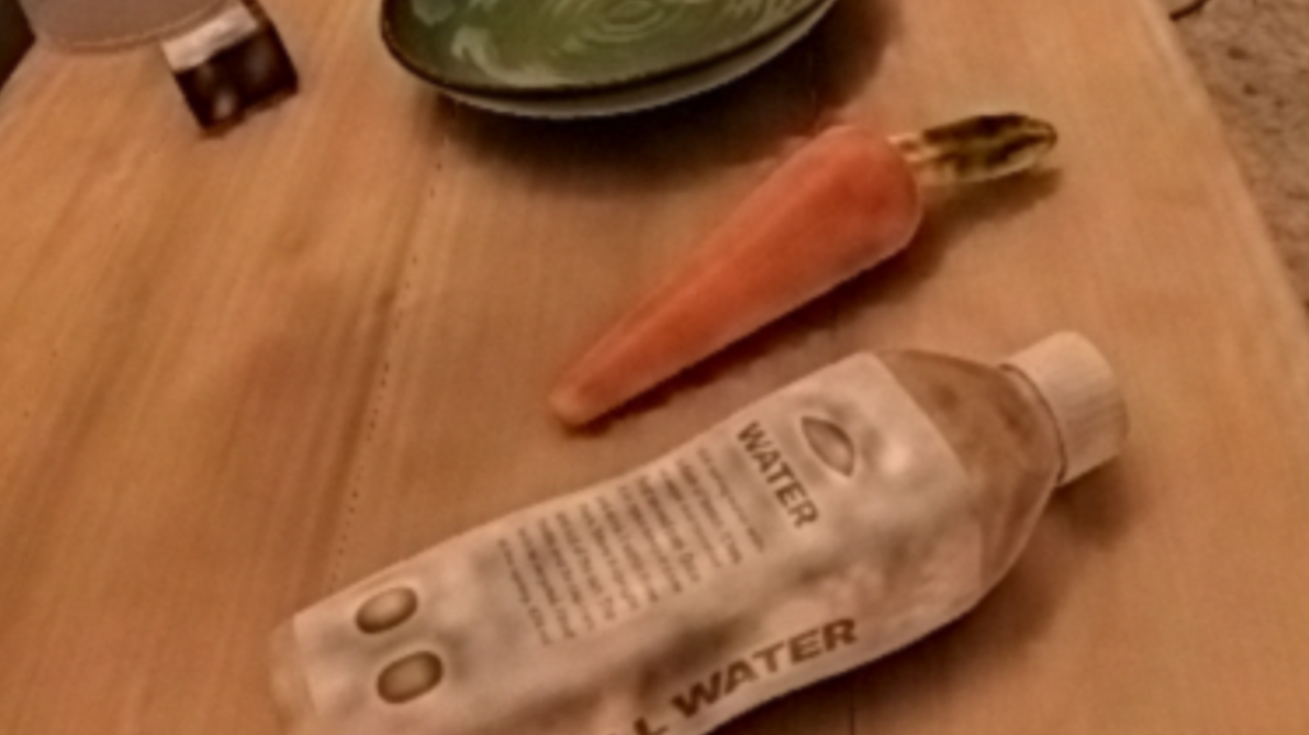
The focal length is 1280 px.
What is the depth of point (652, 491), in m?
0.283
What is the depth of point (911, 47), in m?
0.454
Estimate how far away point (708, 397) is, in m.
0.371
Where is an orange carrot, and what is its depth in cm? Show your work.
Pixel: (715, 288)
Edge pixels: (752, 193), (818, 295)
Span in pixels = sqrt((818 - 752)^2 + (295 - 193)^2) = 121 px
Real span: about 3.6 cm
Depth = focal length * real span / span in pixels = 1280 * 3.6 / 121 = 38.1 cm
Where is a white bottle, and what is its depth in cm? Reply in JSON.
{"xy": [761, 607], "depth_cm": 26.4}
